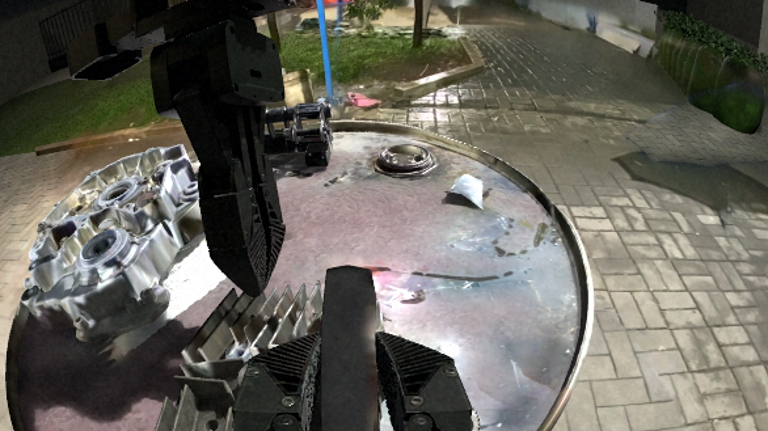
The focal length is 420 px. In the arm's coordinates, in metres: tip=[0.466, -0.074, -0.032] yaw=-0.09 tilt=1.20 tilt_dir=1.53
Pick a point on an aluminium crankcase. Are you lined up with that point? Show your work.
Aluminium crankcase: pixel (121, 232)
Going straight down, the gripper lands at: (355, 374)
Error right in the picture ≈ -0.209 m
Error up in the picture ≈ 0.146 m
Picture right, in the arm's axes = (cos(yaw), sin(yaw)) = (cos(-0.09), sin(-0.09)) = (0.996, -0.090)
Picture up, in the arm's axes = (-sin(yaw), cos(yaw)) = (0.090, 0.996)
Move = error right * picture right + error up * picture up = -0.209 * (0.996, -0.090) + 0.146 * (0.090, 0.996) = (-0.195, 0.164) m
New position = tip + move = (0.466, -0.074) + (-0.195, 0.164) = (0.271, 0.090) m
Distance to move = sqrt((-0.195)^2 + 0.164^2) = 0.255 m
Lined up (within 0.02 m)? 0.255 >= 0.02, so no
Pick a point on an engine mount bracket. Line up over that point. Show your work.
Engine mount bracket: pixel (307, 138)
Going straight down, the gripper lands at: (355, 374)
Error right in the picture ≈ -0.057 m
Error up in the picture ≈ 0.384 m
Picture right, in the arm's axes = (cos(yaw), sin(yaw)) = (cos(-0.09), sin(-0.09)) = (0.996, -0.090)
Picture up, in the arm's axes = (-sin(yaw), cos(yaw)) = (0.090, 0.996)
Move = error right * picture right + error up * picture up = -0.057 * (0.996, -0.090) + 0.384 * (0.090, 0.996) = (-0.022, 0.388) m
New position = tip + move = (0.466, -0.074) + (-0.022, 0.388) = (0.444, 0.314) m
Distance to move = sqrt((-0.022)^2 + 0.388^2) = 0.389 m
Lined up before moving (within 0.02 m)? 0.389 >= 0.02, so no
